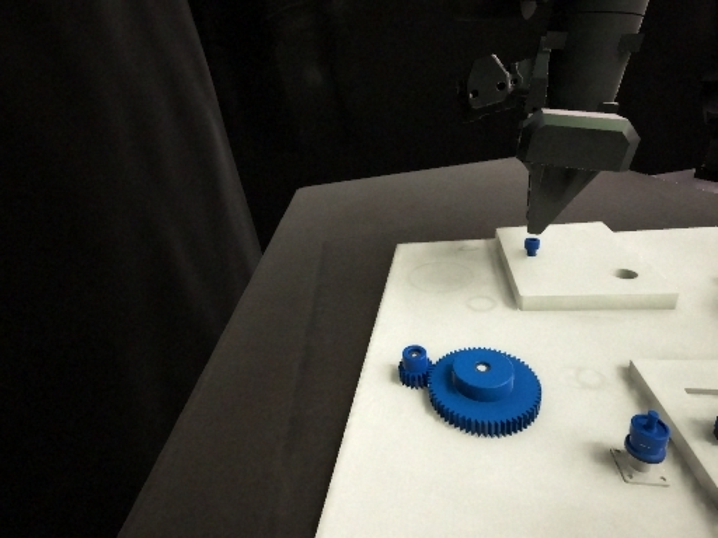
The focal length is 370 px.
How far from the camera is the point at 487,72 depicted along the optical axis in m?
0.256

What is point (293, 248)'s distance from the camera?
0.500m

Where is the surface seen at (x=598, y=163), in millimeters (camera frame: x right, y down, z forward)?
(139, -61, 213)

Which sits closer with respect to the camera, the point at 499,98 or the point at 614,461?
the point at 614,461

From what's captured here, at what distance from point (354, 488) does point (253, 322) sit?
0.645ft

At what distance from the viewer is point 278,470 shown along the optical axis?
0.198m

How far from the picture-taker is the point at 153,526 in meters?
0.180

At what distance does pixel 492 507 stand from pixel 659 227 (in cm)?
39.1

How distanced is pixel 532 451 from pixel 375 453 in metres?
0.078

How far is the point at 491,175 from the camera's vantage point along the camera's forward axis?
70.9cm

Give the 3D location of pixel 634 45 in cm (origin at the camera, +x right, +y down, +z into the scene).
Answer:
(17.7, -14.4, 23.7)

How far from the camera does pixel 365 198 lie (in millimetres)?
689

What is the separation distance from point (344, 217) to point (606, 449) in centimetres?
47.4

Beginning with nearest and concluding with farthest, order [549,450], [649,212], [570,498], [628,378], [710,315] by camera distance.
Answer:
[570,498]
[549,450]
[628,378]
[710,315]
[649,212]

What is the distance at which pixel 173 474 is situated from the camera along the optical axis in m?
0.205

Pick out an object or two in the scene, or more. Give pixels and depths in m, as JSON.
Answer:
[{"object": "blue cylindrical connector", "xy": [656, 432], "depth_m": 0.154}]

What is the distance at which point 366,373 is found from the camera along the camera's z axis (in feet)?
0.813

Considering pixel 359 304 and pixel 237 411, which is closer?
pixel 237 411
